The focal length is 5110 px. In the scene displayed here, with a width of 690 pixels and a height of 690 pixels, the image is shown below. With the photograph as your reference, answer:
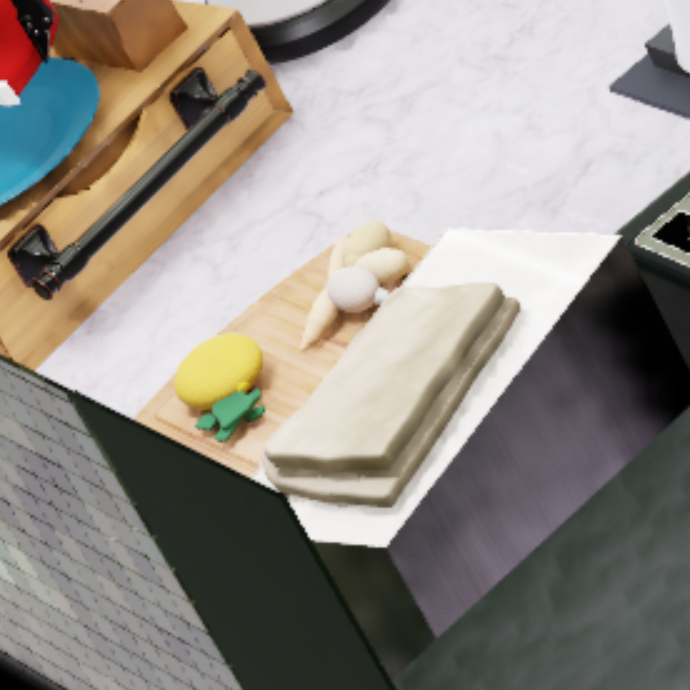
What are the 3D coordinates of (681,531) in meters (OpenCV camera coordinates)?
(0.243, 0.135, 3.696)

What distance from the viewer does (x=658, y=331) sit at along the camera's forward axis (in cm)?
399.8

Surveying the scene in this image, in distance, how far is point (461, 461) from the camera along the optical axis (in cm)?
382.6

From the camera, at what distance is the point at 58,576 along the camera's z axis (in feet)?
13.291

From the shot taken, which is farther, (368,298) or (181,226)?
(181,226)

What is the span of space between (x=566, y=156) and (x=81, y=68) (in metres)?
0.501

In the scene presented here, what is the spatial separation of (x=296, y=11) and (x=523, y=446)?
3.743ft

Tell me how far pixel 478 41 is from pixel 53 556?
994 mm

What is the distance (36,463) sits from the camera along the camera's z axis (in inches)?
152.90

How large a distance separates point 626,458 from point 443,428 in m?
0.194

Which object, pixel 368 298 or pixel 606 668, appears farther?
pixel 368 298

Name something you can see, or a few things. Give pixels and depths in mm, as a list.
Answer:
- folded beige towel [426,346]: 3897 mm
- yellow plush fruit [201,376]: 4482 mm
- small brown box [128,31]: 4776 mm
- blue plate [13,146]: 4776 mm
- plush toy [351,258]: 4540 mm

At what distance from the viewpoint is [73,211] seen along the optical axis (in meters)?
4.723

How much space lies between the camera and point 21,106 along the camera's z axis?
4831 mm

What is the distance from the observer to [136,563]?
3.850 m

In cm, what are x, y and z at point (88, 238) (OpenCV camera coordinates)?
(-23.4, -9.7, 466.0)

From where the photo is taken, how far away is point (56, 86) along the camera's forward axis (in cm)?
482.2

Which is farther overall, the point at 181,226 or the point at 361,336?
the point at 181,226
